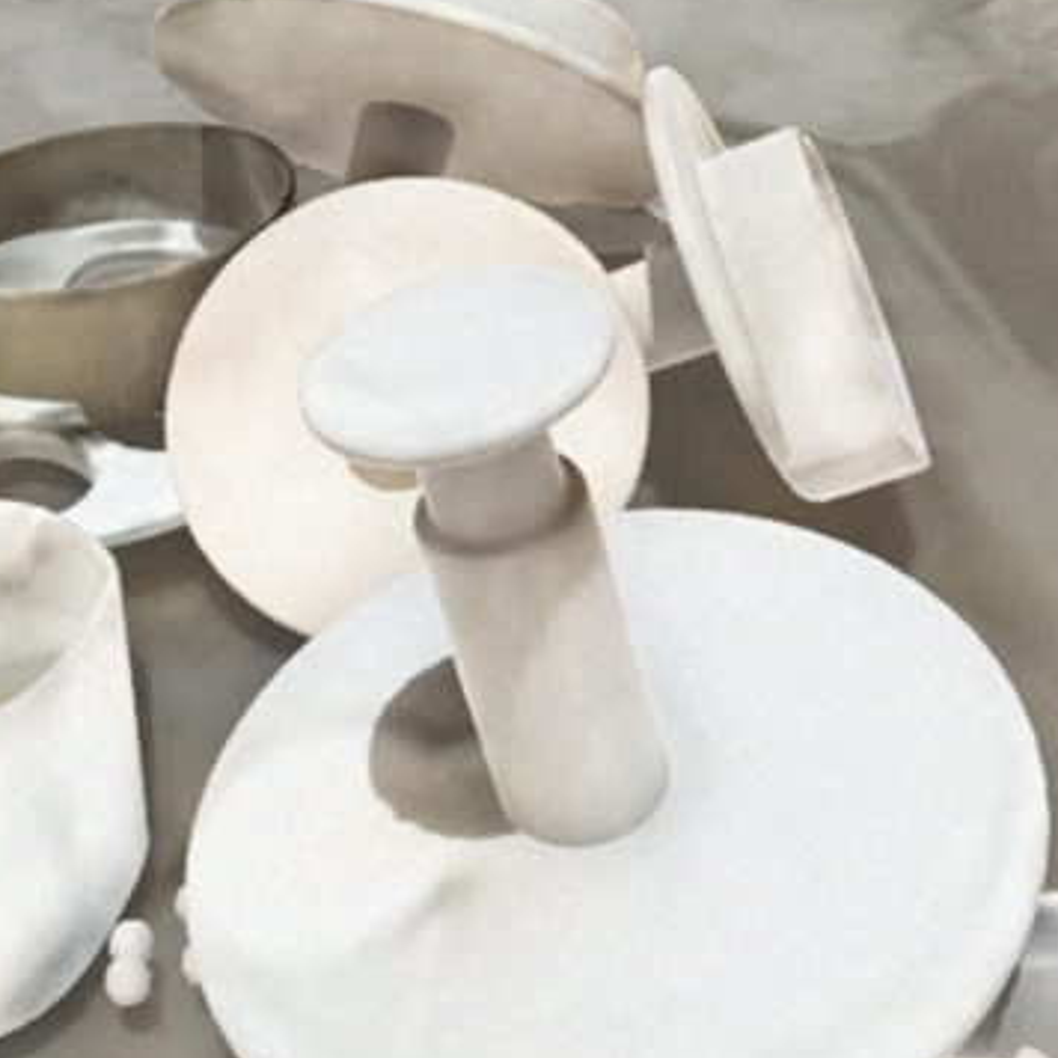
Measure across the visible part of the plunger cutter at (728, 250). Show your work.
Real size ≈ 3.7 cm
Opposite edges: (659, 69), (824, 498)
Size in pixels = sqrt((824 - 659)^2 + (498 - 69)^2) = 460 px
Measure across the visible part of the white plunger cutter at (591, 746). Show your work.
Real size ≈ 5.3 cm
Opposite edges: (279, 672), (1045, 855)
Size in pixels = sqrt((1045 - 279)^2 + (855 - 672)^2) = 788 px
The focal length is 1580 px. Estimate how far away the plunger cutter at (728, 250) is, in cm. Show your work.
Depth = focal length * real size / size in pixels = 1580 * 3.7 / 460 = 12.7 cm
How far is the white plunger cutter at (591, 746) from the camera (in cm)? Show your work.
Depth = focal length * real size / size in pixels = 1580 * 5.3 / 788 = 10.6 cm
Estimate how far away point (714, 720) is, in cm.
10.3
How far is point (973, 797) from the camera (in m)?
0.092
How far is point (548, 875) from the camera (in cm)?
9.6
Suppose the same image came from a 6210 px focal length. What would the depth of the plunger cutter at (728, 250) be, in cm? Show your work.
Depth = focal length * real size / size in pixels = 6210 * 3.7 / 460 = 50.0 cm
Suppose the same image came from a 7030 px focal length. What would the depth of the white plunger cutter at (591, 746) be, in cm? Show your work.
Depth = focal length * real size / size in pixels = 7030 * 5.3 / 788 = 47.3 cm
